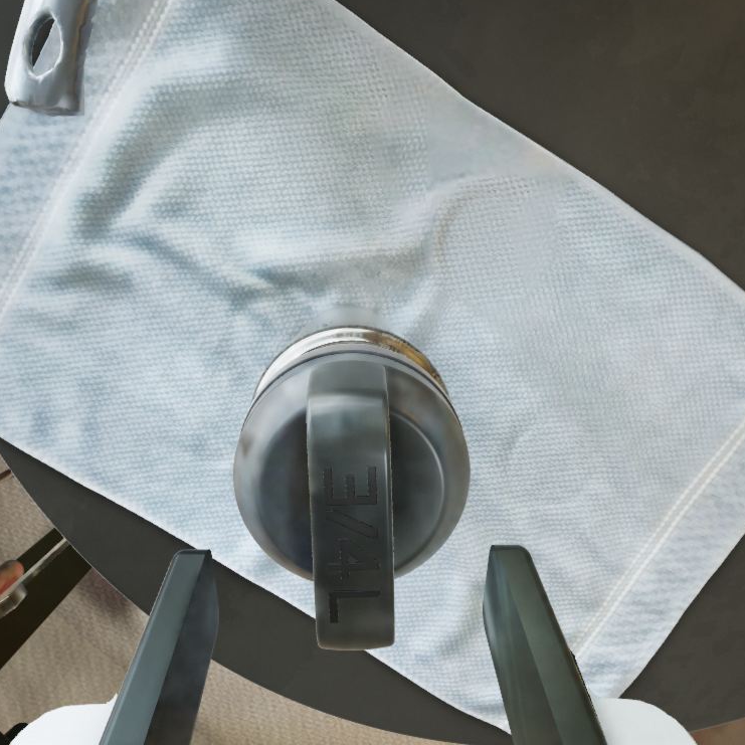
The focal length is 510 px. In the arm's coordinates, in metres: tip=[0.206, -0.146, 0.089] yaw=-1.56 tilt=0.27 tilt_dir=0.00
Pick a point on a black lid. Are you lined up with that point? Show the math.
Black lid: pixel (333, 469)
Spot straight below the gripper: (351, 533)
Error right in the picture ≈ -0.004 m
Error up in the picture ≈ 0.016 m
Picture right, in the arm's axes = (cos(yaw), sin(yaw)) = (cos(-1.56), sin(-1.56)) = (0.011, -1.000)
Picture up, in the arm's axes = (-sin(yaw), cos(yaw)) = (1.000, 0.011)
Move = error right × picture right + error up × picture up = -0.004 × (0.011, -1.000) + 0.016 × (1.000, 0.011) = (0.016, 0.004) m
Target = tip + move = (0.206, -0.146) + (0.016, 0.004) = (0.222, -0.142) m
Length of the move = √(0.016² + 0.004²) = 0.016 m
Lined up (within 0.02 m)? 0.016 < 0.02, so yes
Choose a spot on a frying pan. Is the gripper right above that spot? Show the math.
Frying pan: pixel (55, 95)
Spot straight below the gripper: (351, 533)
Error right in the picture ≈ -0.165 m
Error up in the picture ≈ 0.162 m
Picture right, in the arm's axes = (cos(yaw), sin(yaw)) = (cos(-1.56), sin(-1.56)) = (0.011, -1.000)
Picture up, in the arm's axes = (-sin(yaw), cos(yaw)) = (1.000, 0.011)
Move = error right × picture right + error up × picture up = -0.165 × (0.011, -1.000) + 0.162 × (1.000, 0.011) = (0.160, 0.167) m
Target = tip + move = (0.206, -0.146) + (0.160, 0.167) = (0.366, 0.021) m
Length of the move = √(0.160² + 0.167²) = 0.231 m
Lined up (within 0.02 m)? 0.231 ≥ 0.02, so no
